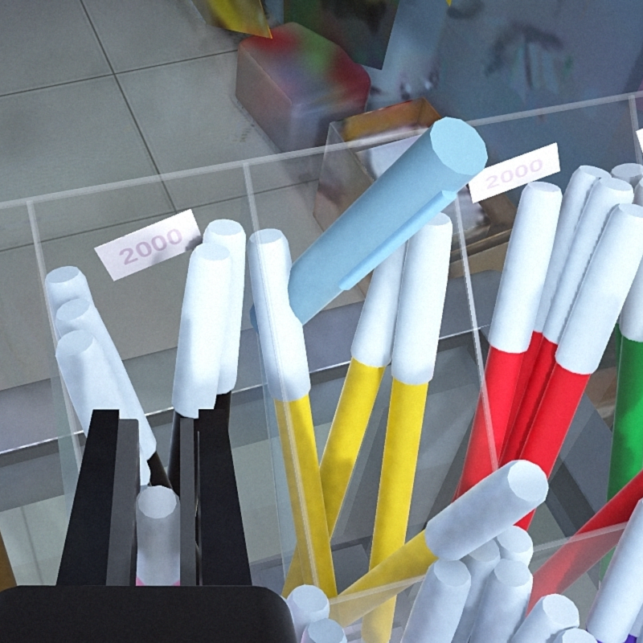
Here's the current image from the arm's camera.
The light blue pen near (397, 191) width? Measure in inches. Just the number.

0.5

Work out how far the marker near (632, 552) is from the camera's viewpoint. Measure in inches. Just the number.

9.1

